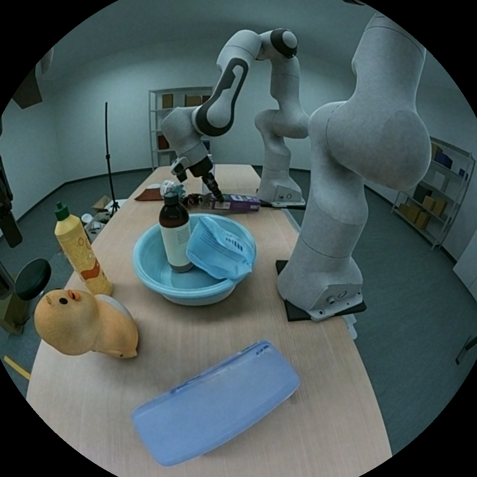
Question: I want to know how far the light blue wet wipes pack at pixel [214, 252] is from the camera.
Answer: 286 mm

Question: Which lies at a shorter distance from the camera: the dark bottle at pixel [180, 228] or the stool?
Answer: the dark bottle

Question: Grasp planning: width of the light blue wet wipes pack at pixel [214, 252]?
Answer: 104 mm

